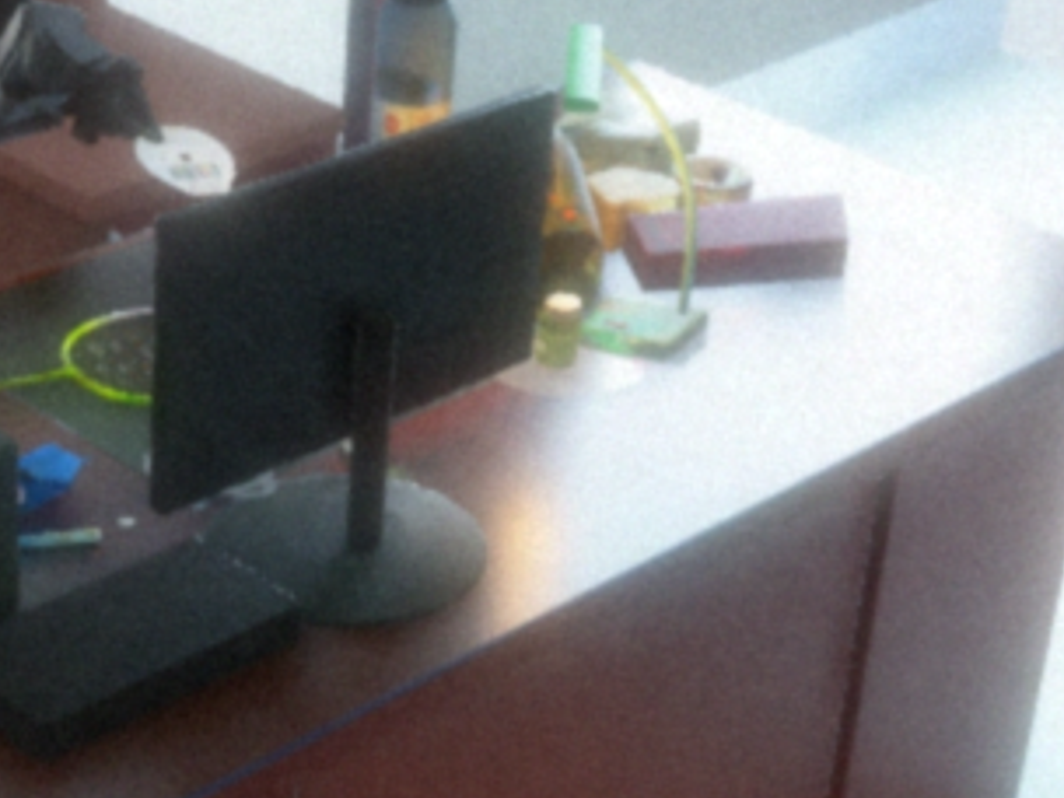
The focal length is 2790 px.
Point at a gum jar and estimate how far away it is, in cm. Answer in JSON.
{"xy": [551, 334], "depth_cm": 299.9}
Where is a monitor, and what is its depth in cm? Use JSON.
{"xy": [257, 362], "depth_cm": 247.3}
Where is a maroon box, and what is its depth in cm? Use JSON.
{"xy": [726, 253], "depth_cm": 319.8}
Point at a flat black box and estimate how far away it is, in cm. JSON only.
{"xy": [229, 624], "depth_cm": 249.0}
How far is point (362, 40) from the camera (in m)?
4.478
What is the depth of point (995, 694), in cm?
348.1
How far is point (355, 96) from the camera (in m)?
4.532
